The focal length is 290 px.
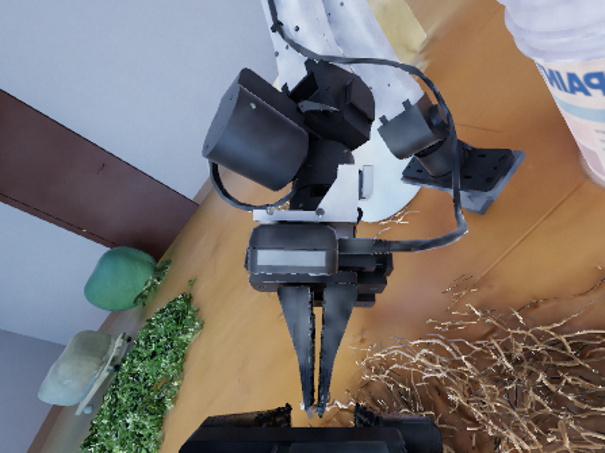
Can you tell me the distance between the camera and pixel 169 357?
137.5cm

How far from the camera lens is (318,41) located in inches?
10.82

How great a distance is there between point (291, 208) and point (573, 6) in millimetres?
283

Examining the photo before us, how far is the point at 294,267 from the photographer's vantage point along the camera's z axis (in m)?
0.128

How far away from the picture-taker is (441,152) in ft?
1.415

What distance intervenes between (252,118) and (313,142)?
69 millimetres

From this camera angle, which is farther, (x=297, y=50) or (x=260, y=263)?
(x=297, y=50)

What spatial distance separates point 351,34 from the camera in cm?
37.4

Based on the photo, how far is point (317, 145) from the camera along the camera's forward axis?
0.248 metres

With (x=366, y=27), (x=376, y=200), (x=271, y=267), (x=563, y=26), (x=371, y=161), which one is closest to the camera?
(x=271, y=267)

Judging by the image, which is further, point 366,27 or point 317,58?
point 366,27

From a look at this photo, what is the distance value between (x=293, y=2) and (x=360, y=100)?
0.119 meters

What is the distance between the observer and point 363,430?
0.089 metres

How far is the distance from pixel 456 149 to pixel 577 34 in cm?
12.6

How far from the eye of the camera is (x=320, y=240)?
0.128m

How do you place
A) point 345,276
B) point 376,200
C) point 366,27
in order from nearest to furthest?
point 345,276
point 366,27
point 376,200

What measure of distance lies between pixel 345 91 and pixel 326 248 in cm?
18.2

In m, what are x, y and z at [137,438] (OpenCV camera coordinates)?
(-0.619, 0.815, 1.127)

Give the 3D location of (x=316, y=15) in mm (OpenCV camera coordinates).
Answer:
(16, -207, 293)

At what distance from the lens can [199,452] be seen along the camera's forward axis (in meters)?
0.089

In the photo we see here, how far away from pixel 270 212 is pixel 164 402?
136.2 centimetres

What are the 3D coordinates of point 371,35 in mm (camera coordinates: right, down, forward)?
(91, -240, 367)

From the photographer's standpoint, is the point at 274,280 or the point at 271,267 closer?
the point at 271,267
